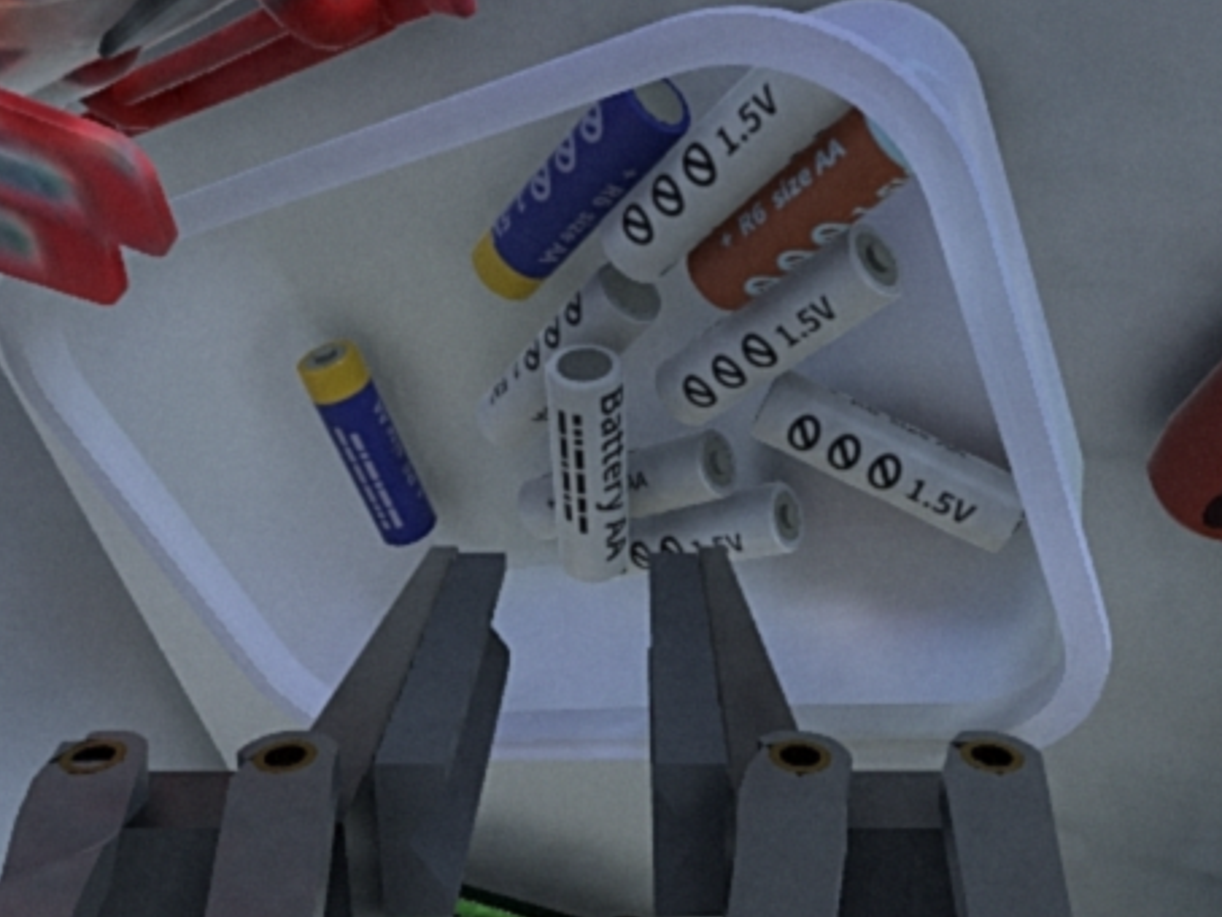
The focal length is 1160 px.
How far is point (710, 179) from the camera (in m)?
0.179
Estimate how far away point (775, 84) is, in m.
0.167
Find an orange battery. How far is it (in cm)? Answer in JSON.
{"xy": [732, 273], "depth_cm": 19.0}
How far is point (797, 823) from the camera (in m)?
0.101
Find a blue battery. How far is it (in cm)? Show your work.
Pixel: (584, 176)
Opposite edges: (550, 156), (609, 213)
Span in pixels = √((609 - 550)² + (213 - 156)²) = 82 px
Physical span ≈ 1.3 cm
Depth = focal length · physical span / span in pixels = 1160 · 1.3 / 82 = 18.4 cm
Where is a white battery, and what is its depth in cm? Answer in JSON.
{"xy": [778, 322], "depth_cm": 19.3}
